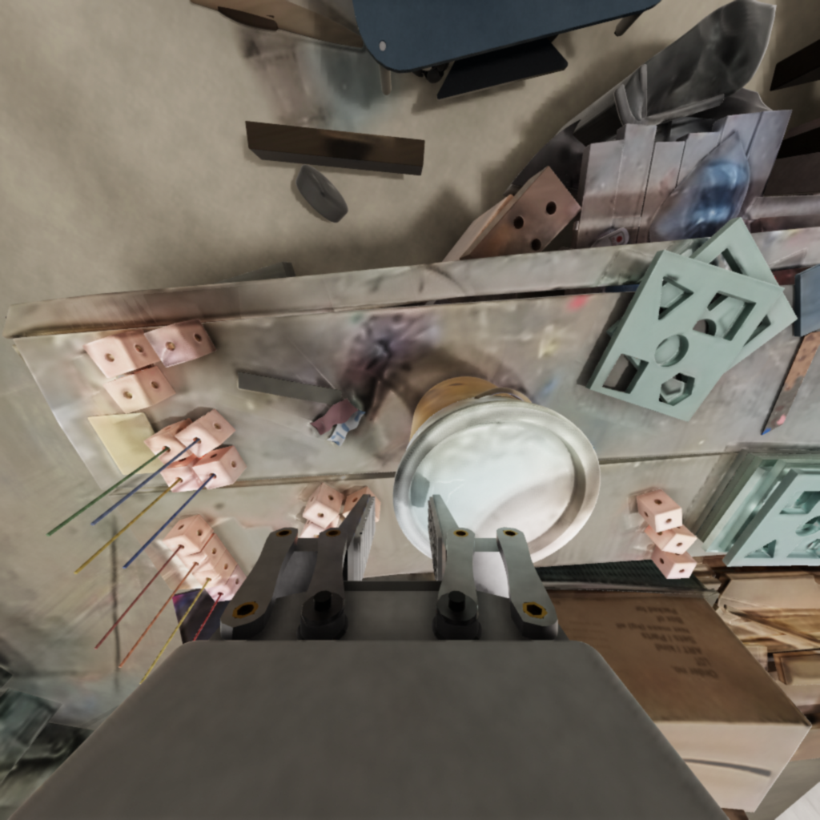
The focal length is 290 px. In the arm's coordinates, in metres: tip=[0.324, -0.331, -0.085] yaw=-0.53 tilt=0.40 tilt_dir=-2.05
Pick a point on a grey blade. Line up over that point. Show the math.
Grey blade: at (268, 387)
Spot straight below the gripper: (401, 503)
Error right in the image ≈ -0.129 m
Error up in the image ≈ 0.034 m
Image right, in the arm's axes = (cos(yaw), sin(yaw)) = (cos(-0.53), sin(-0.53)) = (0.863, -0.506)
Image up, in the arm's axes = (-sin(yaw), cos(yaw)) = (0.506, 0.863)
Move = error right × image right + error up × image up = -0.129 × (0.863, -0.506) + 0.034 × (0.506, 0.863) = (-0.094, 0.095) m
Target = tip + move = (0.324, -0.331) + (-0.094, 0.095) = (0.230, -0.236) m
Distance to move = √((-0.094)² + 0.095²) = 0.134 m
Lined up to begin with (within 0.02 m)? 0.134 ≥ 0.02, so no
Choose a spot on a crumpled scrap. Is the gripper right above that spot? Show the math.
Crumpled scrap: at (346, 420)
Spot straight below the gripper: (401, 503)
Error right in the image ≈ -0.056 m
Error up in the image ≈ 0.004 m
Image right, in the arm's axes = (cos(yaw), sin(yaw)) = (cos(-0.53), sin(-0.53)) = (0.863, -0.506)
Image up, in the arm's axes = (-sin(yaw), cos(yaw)) = (0.506, 0.863)
Move = error right × image right + error up × image up = -0.056 × (0.863, -0.506) + 0.004 × (0.506, 0.863) = (-0.046, 0.032) m
Target = tip + move = (0.324, -0.331) + (-0.046, 0.032) = (0.278, -0.299) m
Distance to move = √((-0.046)² + 0.032²) = 0.056 m
Lined up (within 0.02 m)? 0.056 ≥ 0.02, so no
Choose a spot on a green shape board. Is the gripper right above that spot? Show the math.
Green shape board: at (700, 281)
Spot straight below the gripper: (401, 503)
Error right in the image ≈ 0.245 m
Error up in the image ≈ 0.130 m
Image right, in the arm's axes = (cos(yaw), sin(yaw)) = (cos(-0.53), sin(-0.53)) = (0.863, -0.506)
Image up, in the arm's axes = (-sin(yaw), cos(yaw)) = (0.506, 0.863)
Move = error right × image right + error up × image up = 0.245 × (0.863, -0.506) + 0.130 × (0.506, 0.863) = (0.277, -0.012) m
Target = tip + move = (0.324, -0.331) + (0.277, -0.012) = (0.601, -0.343) m
Distance to move = √(0.277² + (-0.012)²) = 0.277 m
Lined up (within 0.02 m)? 0.277 ≥ 0.02, so no
